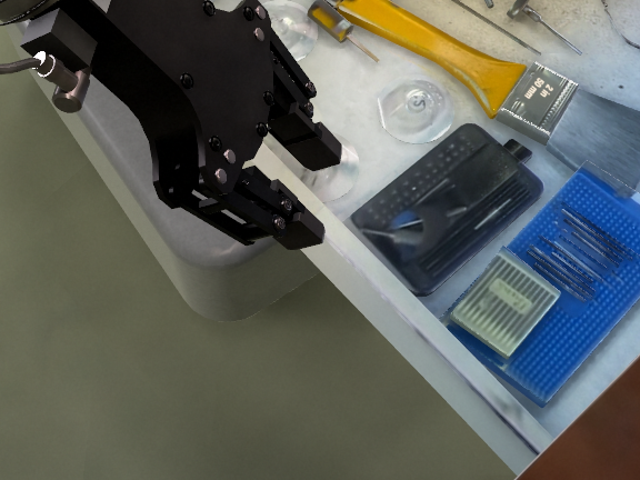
(1) Report the depth value at the black tool case at (441, 200). Tell me briefly.
Solution: The camera is 65.9 centimetres from the black tool case at (441, 200).
(2) Report the depth value at the yellow paint brush at (612, 123). Tell me briefly.
Solution: The camera is 67.8 centimetres from the yellow paint brush at (612, 123).
(3) Report the depth value at the clear round disc at (425, 119). Tell me briefly.
Solution: The camera is 68.1 centimetres from the clear round disc at (425, 119).
(4) Report the depth value at pixel (419, 336). Tell me briefly.
Solution: The camera is 60.5 centimetres from pixel (419, 336).
